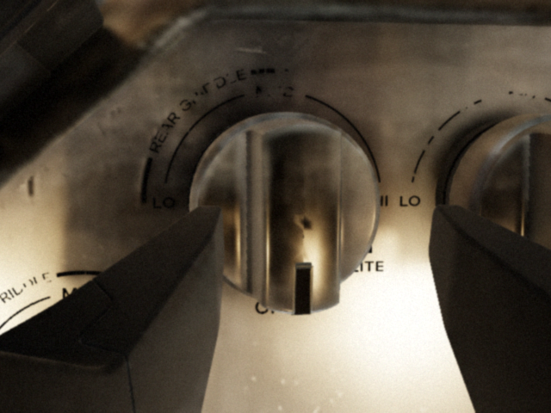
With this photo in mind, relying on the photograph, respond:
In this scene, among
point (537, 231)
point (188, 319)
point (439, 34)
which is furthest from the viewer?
point (439, 34)

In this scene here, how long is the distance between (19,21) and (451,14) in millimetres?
100

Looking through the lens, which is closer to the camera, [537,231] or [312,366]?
[537,231]

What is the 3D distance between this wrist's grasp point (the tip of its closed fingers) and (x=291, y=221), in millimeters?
10

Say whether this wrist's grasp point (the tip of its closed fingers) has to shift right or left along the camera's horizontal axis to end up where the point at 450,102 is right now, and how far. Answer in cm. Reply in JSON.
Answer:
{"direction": "right", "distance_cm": 3.5}

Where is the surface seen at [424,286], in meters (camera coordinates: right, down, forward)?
(0.039, 0.021, 0.164)

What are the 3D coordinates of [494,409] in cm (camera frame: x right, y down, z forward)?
(3.0, 2.8, 8.5)

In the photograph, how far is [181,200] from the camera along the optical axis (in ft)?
0.509

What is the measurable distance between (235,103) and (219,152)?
2.6 cm

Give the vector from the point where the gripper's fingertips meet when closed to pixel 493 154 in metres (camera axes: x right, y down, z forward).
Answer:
(0.039, -0.016, 0.027)

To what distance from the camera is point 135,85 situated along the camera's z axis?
0.151 metres

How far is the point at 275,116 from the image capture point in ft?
0.440

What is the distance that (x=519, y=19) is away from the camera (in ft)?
0.517

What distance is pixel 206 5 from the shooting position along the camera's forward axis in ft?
0.496

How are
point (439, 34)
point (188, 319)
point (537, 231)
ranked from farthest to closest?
1. point (439, 34)
2. point (537, 231)
3. point (188, 319)

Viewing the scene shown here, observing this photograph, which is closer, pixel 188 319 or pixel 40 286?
pixel 188 319

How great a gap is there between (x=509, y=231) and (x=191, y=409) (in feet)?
0.172

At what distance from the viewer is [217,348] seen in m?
0.161

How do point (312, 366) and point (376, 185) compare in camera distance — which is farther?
point (312, 366)

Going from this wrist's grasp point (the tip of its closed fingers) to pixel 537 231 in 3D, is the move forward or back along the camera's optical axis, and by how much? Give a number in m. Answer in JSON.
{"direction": "forward", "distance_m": 0.025}

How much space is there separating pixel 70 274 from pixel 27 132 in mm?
36

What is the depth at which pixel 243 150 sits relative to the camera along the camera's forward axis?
0.131 m

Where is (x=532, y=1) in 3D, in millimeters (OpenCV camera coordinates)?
(67, -53, 162)

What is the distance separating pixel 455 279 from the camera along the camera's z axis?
95 mm

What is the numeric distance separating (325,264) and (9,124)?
0.307 feet

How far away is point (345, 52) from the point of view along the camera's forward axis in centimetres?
15.4

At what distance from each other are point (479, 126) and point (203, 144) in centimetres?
7.0
